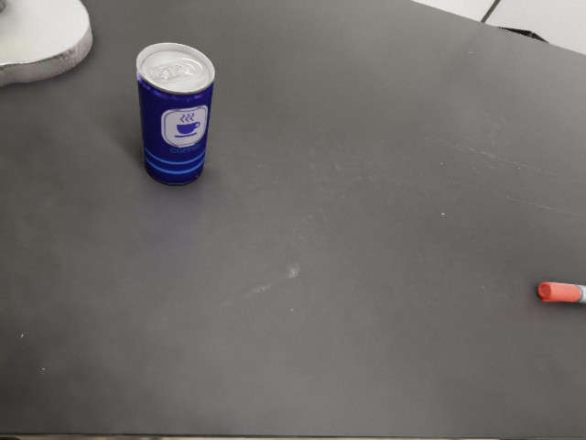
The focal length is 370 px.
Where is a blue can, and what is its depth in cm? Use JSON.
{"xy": [167, 140], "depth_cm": 28.2}
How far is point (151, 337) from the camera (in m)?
0.259
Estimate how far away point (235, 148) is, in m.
0.373
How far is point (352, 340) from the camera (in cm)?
29.8
